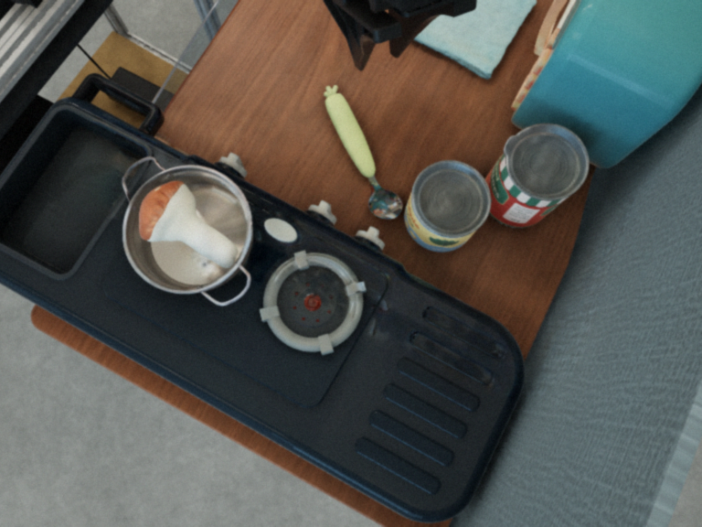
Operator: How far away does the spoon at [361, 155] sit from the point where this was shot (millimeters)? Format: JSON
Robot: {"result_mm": 512}
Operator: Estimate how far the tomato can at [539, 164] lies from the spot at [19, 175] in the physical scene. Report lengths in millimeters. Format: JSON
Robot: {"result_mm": 438}
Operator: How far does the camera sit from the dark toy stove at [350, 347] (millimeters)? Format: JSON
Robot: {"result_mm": 440}
